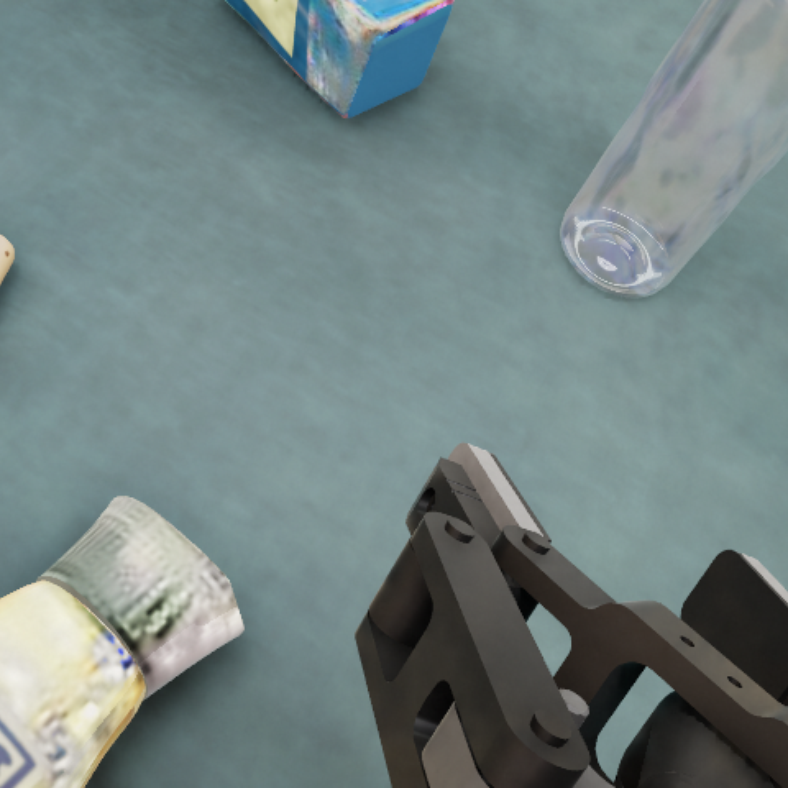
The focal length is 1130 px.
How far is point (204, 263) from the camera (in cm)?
43.7
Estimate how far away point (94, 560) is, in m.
0.318
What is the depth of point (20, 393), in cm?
38.8
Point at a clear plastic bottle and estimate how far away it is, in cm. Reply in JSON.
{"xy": [731, 51], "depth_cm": 37.9}
